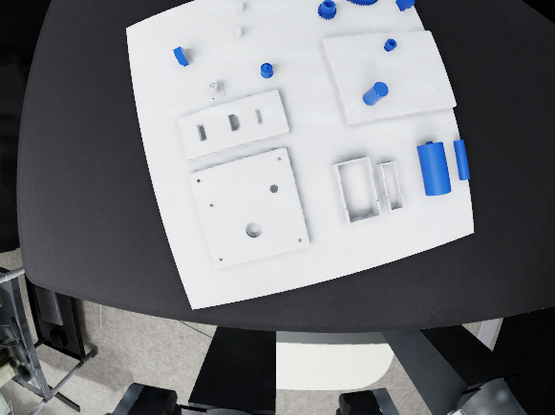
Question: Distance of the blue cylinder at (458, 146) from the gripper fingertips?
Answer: 13.3 inches.

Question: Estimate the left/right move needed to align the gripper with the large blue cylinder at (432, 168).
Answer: 7.1 inches right.

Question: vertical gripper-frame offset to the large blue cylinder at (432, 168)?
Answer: 3.3 inches up.

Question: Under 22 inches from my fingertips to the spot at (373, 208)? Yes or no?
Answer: Yes.

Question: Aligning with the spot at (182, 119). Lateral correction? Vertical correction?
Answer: 3.7 inches left, then 5.3 inches up.

